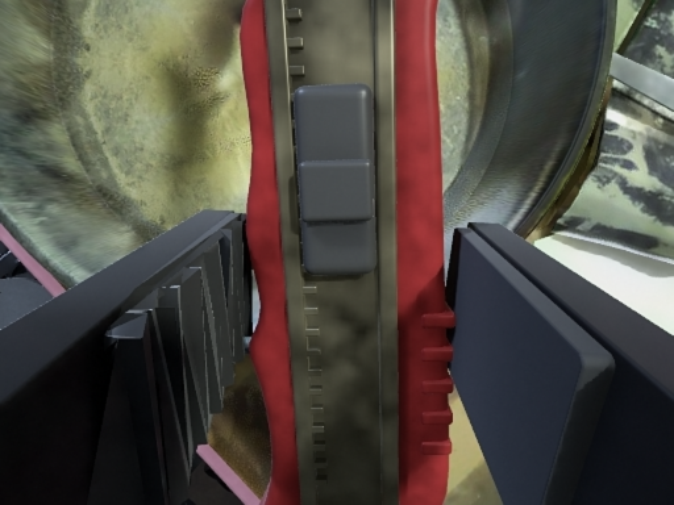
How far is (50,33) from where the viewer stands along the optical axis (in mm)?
157

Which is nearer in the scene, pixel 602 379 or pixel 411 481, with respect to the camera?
pixel 602 379

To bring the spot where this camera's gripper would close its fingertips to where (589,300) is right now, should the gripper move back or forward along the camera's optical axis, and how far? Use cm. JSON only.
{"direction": "back", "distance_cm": 3.8}

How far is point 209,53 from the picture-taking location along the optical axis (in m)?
0.165

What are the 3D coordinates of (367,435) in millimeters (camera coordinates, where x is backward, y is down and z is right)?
(-80, 38, 6)

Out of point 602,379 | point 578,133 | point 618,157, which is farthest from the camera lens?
point 618,157

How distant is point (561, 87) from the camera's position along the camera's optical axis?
0.133 m

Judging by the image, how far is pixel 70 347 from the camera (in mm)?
32

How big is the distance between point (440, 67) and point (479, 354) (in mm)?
143

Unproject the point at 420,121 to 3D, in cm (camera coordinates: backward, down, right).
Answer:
(-6.6, -2.2, 1.4)

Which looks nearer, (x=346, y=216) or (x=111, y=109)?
(x=346, y=216)

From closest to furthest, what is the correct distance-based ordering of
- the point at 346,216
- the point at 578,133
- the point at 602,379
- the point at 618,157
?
the point at 602,379, the point at 346,216, the point at 578,133, the point at 618,157

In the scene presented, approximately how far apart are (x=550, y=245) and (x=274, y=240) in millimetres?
145

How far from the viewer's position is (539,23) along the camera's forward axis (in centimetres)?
14.4

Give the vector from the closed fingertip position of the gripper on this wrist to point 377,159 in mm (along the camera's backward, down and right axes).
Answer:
(17, -22, 5)

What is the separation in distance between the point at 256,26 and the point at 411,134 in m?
0.031

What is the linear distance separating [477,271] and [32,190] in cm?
15.0

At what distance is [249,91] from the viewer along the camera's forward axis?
0.066 m

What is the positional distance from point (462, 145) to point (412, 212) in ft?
0.371

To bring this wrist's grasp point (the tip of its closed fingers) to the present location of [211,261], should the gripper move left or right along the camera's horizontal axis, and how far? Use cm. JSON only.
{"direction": "left", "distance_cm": 2.1}

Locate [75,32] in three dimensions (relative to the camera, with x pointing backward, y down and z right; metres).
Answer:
(-0.163, -0.092, -0.109)

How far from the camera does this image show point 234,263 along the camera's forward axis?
72 millimetres

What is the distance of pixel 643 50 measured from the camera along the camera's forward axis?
15.8 cm

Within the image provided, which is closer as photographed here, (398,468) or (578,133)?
(398,468)

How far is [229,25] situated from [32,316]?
0.539ft

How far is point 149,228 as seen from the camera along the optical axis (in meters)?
0.167

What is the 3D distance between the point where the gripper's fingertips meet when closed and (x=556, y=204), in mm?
131
